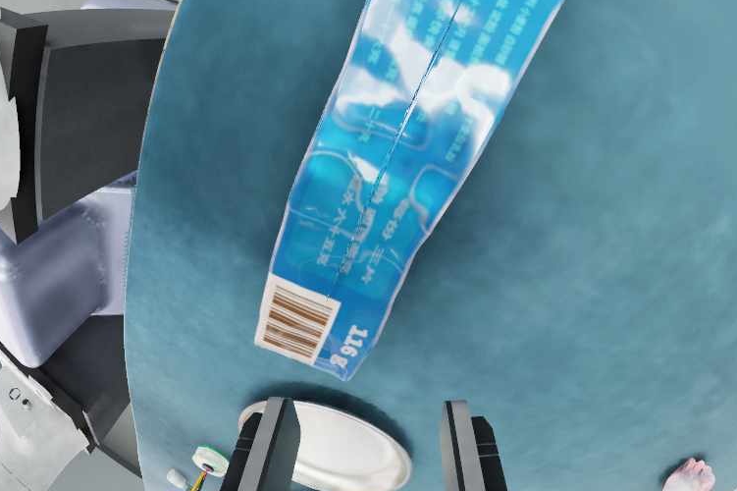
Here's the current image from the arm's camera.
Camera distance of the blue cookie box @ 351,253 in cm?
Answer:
The depth is 11.3 cm.
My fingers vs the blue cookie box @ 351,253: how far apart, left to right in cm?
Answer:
Roughly 0.5 cm left.
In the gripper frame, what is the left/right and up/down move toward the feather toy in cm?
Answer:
17.4 cm left and 21.0 cm down in the end effector's frame.
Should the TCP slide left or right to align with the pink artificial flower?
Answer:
For the pink artificial flower, it's right.
